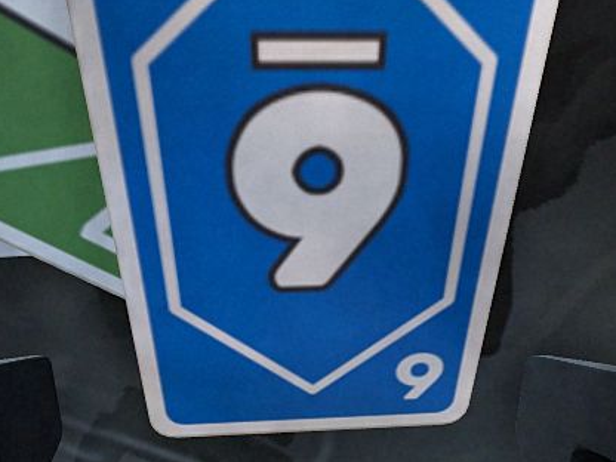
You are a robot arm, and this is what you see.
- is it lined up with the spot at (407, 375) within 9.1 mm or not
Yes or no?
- No.
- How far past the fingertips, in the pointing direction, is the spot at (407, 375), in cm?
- 0.7 cm.
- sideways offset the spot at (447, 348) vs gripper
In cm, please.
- Right: 2.6 cm.
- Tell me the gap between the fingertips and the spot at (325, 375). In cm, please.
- 0.8 cm.
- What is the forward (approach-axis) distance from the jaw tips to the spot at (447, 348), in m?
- 0.006 m.
